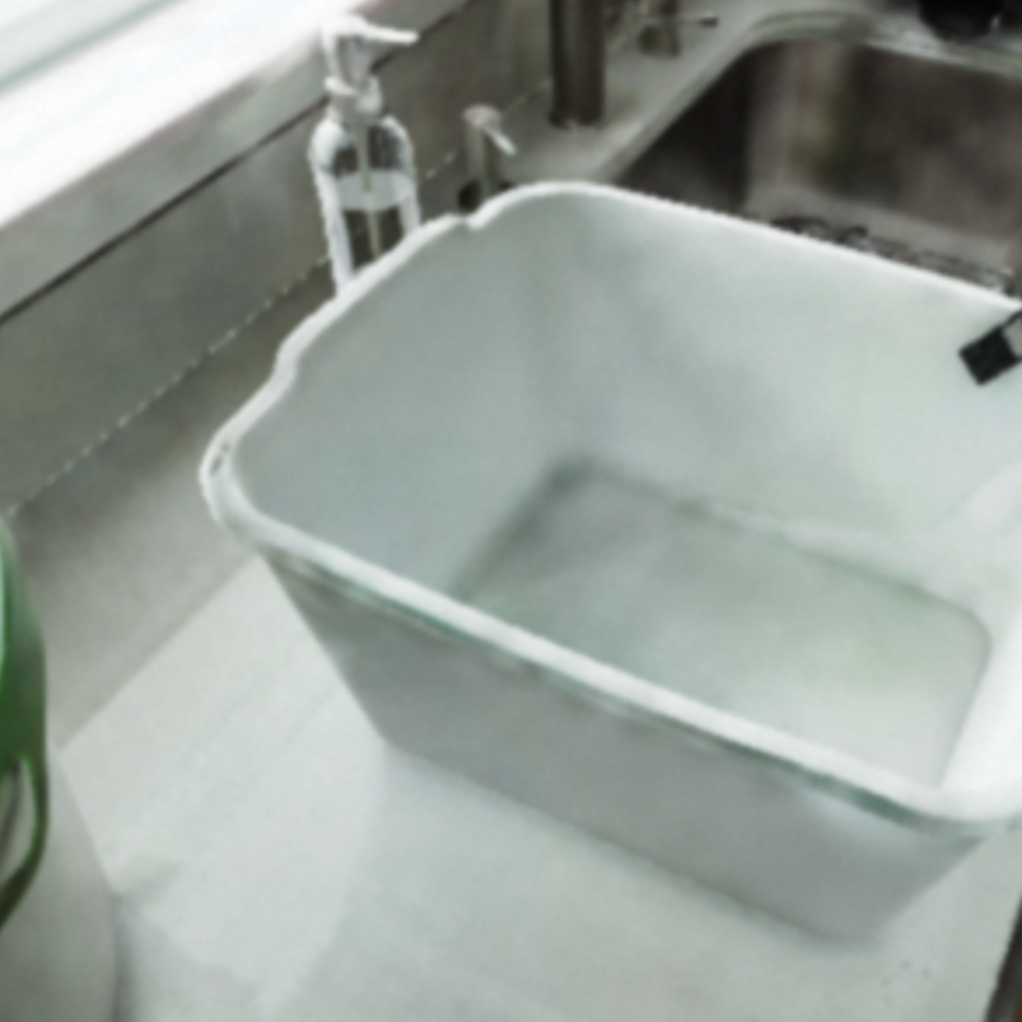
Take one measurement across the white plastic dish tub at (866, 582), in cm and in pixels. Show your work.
Physical size ~ 32.6 cm
Opposite edges: (573, 829), (768, 227)
Apparent size = sqrt((768 - 573)**2 + (829 - 227)**2) = 633 px
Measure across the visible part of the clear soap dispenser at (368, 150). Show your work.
Physical size ~ 6.6 cm
Opposite edges: (312, 152), (412, 150)
Apparent size = sqrt((412 - 312)**2 + (152 - 150)**2) = 100 px
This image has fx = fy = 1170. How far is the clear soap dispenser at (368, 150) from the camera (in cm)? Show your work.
Depth = focal length * physical size / apparent size = 1170 * 6.6 / 100 = 77.2 cm
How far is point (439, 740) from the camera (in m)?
0.553
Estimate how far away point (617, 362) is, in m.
0.696
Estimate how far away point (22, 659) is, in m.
0.379
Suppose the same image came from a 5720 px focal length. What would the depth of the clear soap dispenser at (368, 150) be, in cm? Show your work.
Depth = focal length * physical size / apparent size = 5720 * 6.6 / 100 = 377.5 cm
